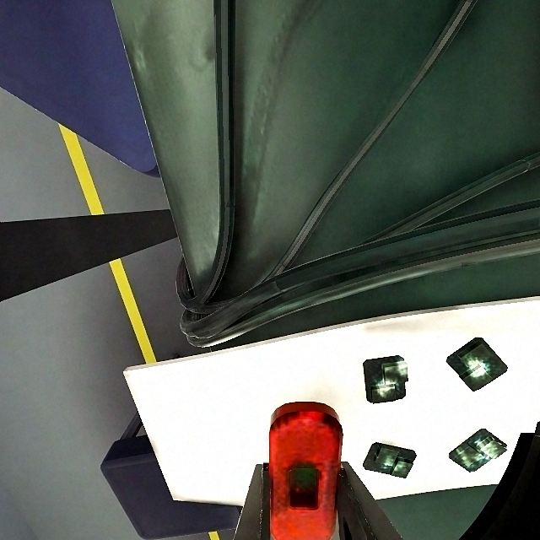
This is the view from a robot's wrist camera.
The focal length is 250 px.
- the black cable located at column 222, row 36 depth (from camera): 2.1 in
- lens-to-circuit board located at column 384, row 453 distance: 4.2 in
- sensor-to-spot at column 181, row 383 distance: 4.1 in
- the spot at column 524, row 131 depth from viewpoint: 3.1 in
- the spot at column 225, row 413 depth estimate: 4.2 in
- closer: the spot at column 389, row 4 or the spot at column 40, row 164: the spot at column 389, row 4
